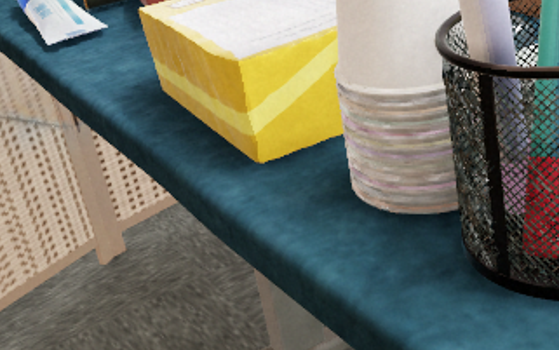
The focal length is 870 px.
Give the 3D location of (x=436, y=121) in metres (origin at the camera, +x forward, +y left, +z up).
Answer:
(0.384, -0.066, 0.023)

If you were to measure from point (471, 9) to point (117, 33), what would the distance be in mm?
504

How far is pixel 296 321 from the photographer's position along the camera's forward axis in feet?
4.678

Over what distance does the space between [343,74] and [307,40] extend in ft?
0.207

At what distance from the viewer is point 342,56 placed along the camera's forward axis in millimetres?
398

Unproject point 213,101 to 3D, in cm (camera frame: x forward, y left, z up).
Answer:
(49.9, 3.8, 4.2)

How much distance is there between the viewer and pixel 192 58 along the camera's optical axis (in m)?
0.499

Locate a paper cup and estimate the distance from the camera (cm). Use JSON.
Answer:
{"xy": [431, 110], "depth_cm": 38.1}

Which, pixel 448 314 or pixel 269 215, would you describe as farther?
pixel 269 215

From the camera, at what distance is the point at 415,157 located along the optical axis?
1.287 feet

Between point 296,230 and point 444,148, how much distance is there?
0.251 ft

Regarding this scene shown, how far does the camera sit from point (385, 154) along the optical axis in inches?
15.72

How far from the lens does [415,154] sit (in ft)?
1.291

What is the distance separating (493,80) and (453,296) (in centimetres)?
9.1

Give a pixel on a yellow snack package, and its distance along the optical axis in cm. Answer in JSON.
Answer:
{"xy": [286, 96], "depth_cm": 46.5}

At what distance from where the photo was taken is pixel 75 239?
177.2 centimetres

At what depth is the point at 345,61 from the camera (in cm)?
39.5

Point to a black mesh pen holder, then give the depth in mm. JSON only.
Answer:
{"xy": [549, 277], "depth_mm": 336}

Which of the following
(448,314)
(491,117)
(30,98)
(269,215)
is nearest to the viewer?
(491,117)
